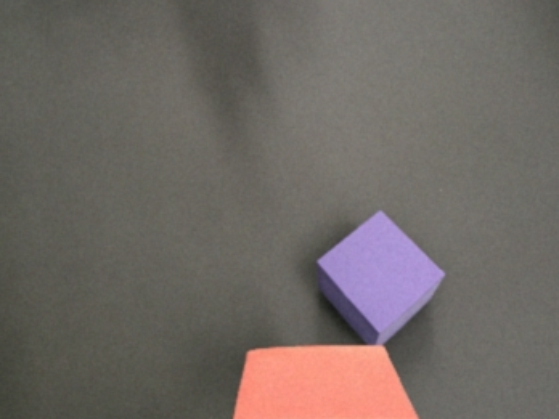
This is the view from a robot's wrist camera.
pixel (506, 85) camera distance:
0.437 m
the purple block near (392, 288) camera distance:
0.304 m
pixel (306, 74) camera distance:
0.469 m
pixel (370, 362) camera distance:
0.190 m
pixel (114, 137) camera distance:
0.457 m
